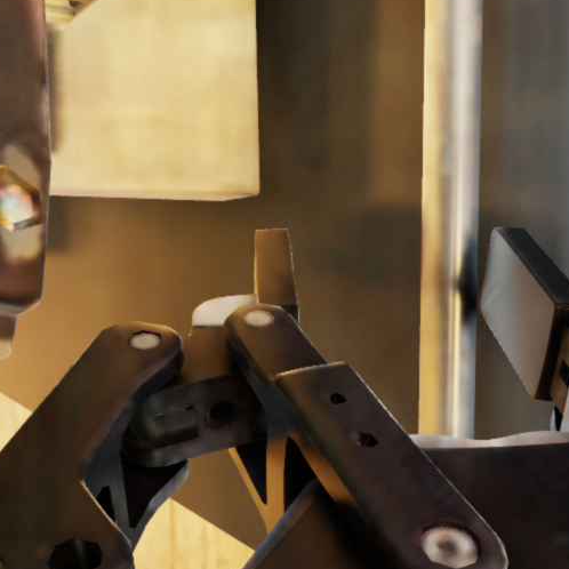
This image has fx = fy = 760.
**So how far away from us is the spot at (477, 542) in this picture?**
7.7 cm.

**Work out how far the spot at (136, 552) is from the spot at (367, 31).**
93.6 cm.

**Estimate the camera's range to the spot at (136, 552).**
103.5 cm.

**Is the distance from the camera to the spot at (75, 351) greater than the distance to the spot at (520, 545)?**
Yep.

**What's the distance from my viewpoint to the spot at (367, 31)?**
24.6 cm.

